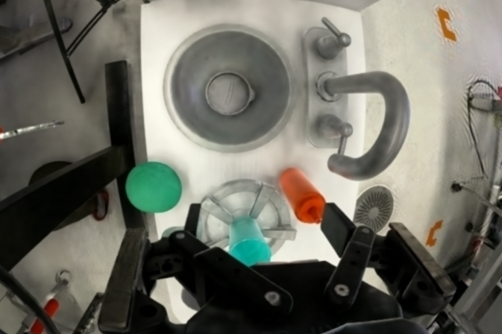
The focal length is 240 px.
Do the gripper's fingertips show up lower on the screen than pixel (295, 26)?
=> Yes.
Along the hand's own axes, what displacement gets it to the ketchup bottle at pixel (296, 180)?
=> It's 5.6 cm right, 1.1 cm down and 9.2 cm forward.
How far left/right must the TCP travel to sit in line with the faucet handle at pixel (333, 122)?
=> Close to 9.7 cm right.
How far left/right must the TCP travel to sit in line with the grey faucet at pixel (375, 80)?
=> Close to 9.4 cm right.
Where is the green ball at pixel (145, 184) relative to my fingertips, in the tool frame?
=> The fingertips will meet the green ball at pixel (145, 184) after a gripper-frame move of 11.2 cm left, 1.3 cm down and 7.7 cm forward.
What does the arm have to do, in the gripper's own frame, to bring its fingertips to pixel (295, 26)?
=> Measured from the fingertips in the gripper's own frame, pixel (295, 26) lies 6.4 cm right, 17.7 cm up and 14.8 cm forward.
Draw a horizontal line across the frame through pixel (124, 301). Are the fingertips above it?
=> Yes.
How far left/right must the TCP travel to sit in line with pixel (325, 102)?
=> Close to 9.9 cm right.
